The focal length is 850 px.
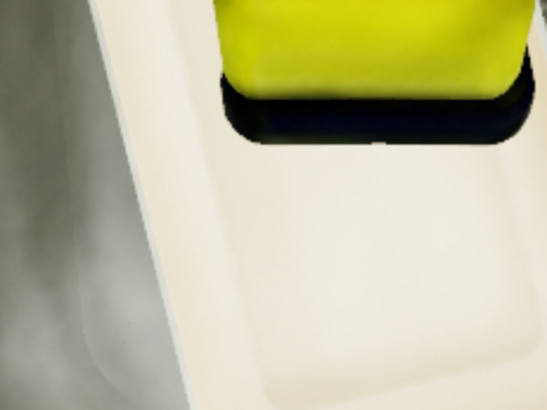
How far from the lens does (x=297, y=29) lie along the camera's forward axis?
105mm

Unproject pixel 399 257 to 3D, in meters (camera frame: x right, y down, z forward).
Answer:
(0.050, 0.019, 0.335)

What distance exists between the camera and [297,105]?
11.6cm

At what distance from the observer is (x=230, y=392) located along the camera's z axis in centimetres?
29.2

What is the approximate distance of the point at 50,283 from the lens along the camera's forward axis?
34.9 centimetres

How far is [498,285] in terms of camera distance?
333mm

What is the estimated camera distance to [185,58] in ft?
1.10

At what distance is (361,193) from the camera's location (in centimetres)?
33.5

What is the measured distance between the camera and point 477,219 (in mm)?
332

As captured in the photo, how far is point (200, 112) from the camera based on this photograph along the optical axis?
338mm
